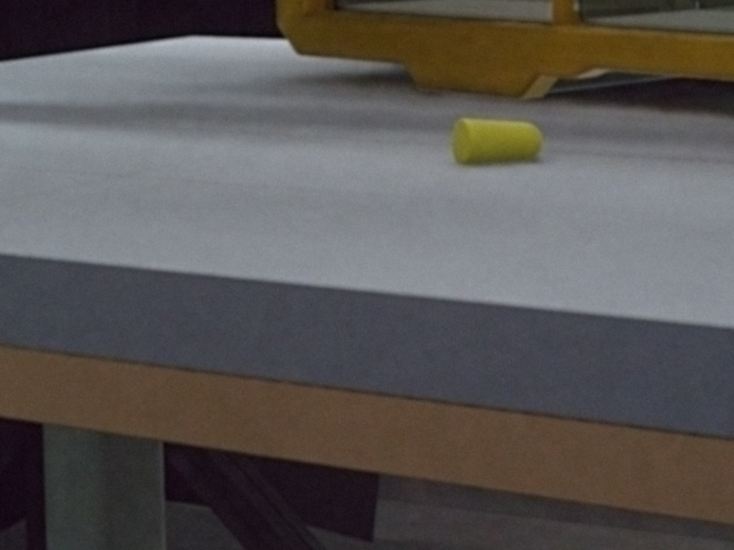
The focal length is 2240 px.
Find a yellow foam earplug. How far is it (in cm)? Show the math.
Location: (488, 148)
Opposite edges: (452, 142), (542, 142)
Size in the image = 542 − 452 = 90 px
True size ≈ 2.5 cm
Depth = focal length × true size ÷ size in the image = 2240 × 2.5 ÷ 90 = 62.2 cm
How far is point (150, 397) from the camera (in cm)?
47.2
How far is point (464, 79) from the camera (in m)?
0.788
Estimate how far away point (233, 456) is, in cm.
198.3
